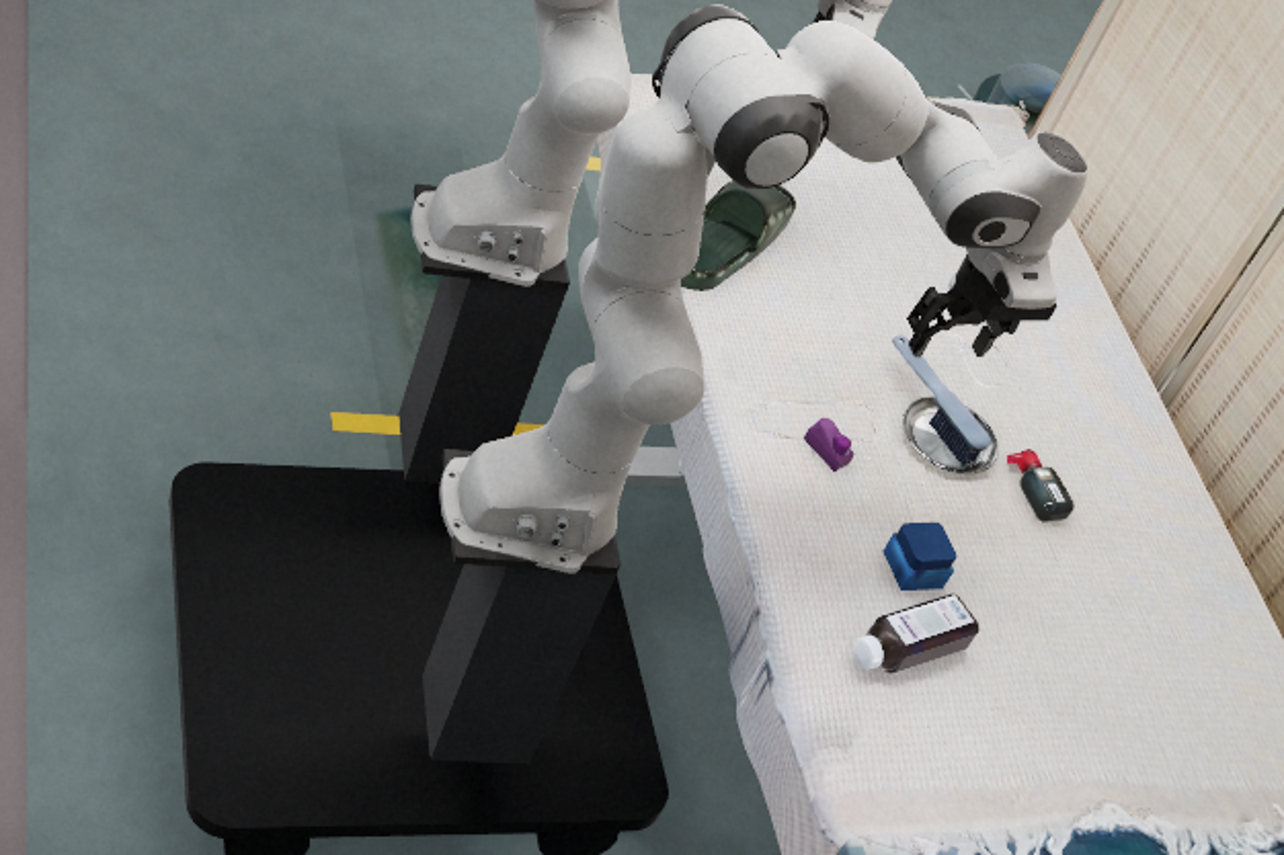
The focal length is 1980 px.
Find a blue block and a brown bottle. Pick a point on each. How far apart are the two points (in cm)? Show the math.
Blue block: at (926, 546), depth ≈ 252.3 cm
Brown bottle: at (926, 640), depth ≈ 241.4 cm
Offset in the image plane ≈ 10.6 cm
Depth offset = 252.3 - 241.4 = 10.9 cm
Distance = √(offset in the image plane² + depth offset²) = √(10.6² + 10.9²) = 15.2 cm
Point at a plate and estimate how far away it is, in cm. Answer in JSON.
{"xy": [938, 452], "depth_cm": 274.1}
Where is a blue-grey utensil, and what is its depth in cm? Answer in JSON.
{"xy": [963, 431], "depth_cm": 271.3}
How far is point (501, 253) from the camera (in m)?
2.73
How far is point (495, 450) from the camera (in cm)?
239.4
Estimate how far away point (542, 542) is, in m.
2.40
